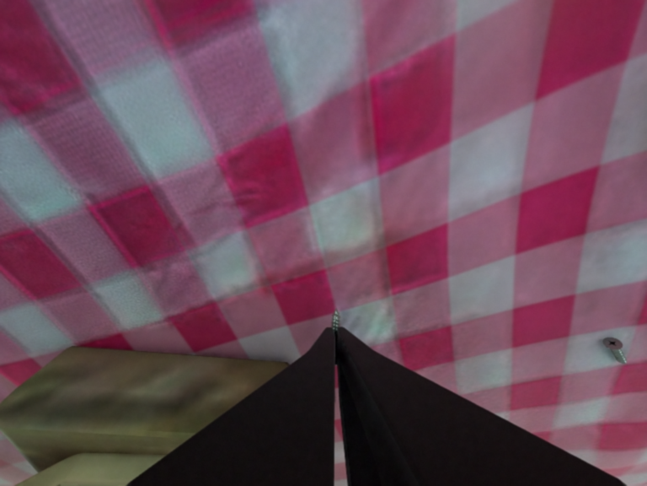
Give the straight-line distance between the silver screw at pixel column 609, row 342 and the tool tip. It's 15.3 centimeters.
